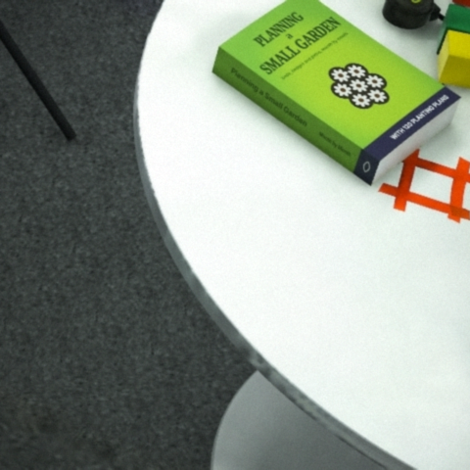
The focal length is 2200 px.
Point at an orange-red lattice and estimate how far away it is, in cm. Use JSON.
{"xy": [409, 162], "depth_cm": 270.4}
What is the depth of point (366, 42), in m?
2.776
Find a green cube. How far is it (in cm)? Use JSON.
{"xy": [465, 21], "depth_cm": 284.0}
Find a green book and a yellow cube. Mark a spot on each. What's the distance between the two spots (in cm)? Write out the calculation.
Green book: at (400, 102), depth ~ 270.8 cm
Yellow cube: at (452, 64), depth ~ 279.6 cm
Difference in the image plane ~ 9.1 cm
Depth difference = 279.6 - 270.8 = 8.8 cm
Total distance = sqrt(difference in the image plane**2 + depth difference**2) = sqrt(9.1**2 + 8.8**2) = 12.7 cm
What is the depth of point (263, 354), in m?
2.433
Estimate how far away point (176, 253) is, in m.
2.526
